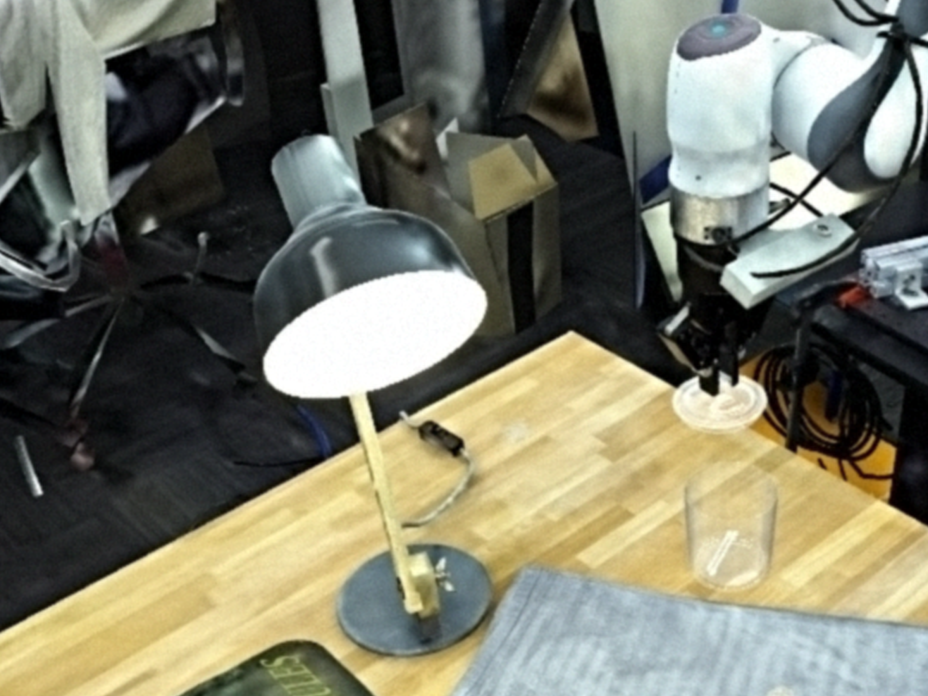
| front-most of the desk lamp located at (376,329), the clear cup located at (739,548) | The desk lamp. |
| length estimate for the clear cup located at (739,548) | 0.12 m. |
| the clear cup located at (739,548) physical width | 0.08 m. |
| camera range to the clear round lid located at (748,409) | 1.27 m. |
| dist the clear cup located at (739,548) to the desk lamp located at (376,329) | 0.43 m. |
